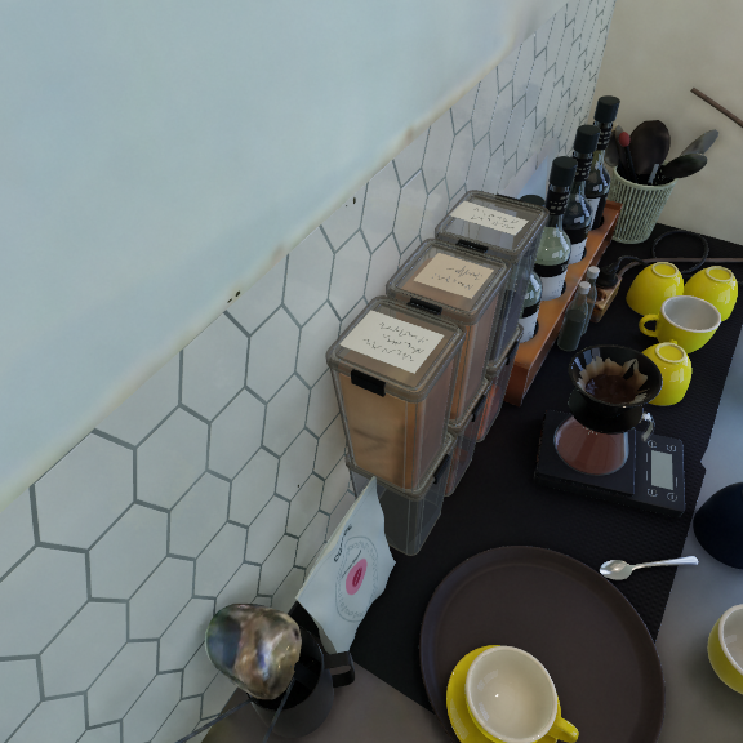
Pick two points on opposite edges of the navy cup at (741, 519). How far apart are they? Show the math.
True span ~ 11.7 cm
Edge pixels: (741, 482), (741, 569)
Span in the image = 569 - 482 = 87 px
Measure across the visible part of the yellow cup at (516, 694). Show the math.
True span ~ 9.6 cm
Edge pixels: (465, 694), (557, 694)
Span in the image = 557 - 465 = 92 px
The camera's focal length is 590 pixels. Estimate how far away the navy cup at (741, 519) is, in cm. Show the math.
Depth = focal length * true span / span in the image = 590 * 11.7 / 87 = 79.3 cm
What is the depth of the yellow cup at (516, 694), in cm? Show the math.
Depth = focal length * true span / span in the image = 590 * 9.6 / 92 = 61.6 cm
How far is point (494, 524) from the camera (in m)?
0.830
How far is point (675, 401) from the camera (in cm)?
94.2
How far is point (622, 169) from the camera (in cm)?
118.3
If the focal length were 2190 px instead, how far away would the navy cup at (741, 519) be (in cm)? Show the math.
Depth = focal length * true span / span in the image = 2190 * 11.7 / 87 = 294.5 cm
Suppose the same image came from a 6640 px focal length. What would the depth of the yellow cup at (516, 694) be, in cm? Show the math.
Depth = focal length * true span / span in the image = 6640 * 9.6 / 92 = 692.9 cm
